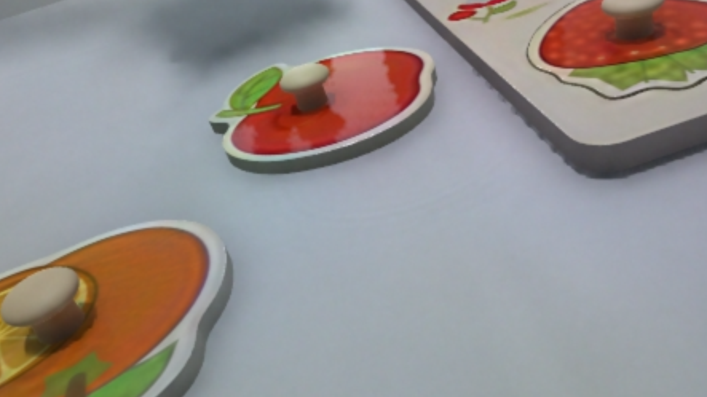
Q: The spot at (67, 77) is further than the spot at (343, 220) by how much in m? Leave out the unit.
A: 0.151
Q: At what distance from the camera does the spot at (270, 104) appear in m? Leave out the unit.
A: 0.176
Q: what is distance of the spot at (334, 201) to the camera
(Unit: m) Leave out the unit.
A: 0.132
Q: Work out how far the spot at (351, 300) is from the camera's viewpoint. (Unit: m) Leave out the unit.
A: 0.105
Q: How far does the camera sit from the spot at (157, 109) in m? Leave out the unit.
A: 0.210
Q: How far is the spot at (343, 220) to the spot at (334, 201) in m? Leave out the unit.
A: 0.008
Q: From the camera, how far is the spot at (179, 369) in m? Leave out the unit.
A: 0.097
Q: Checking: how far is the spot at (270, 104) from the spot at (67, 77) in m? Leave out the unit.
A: 0.143
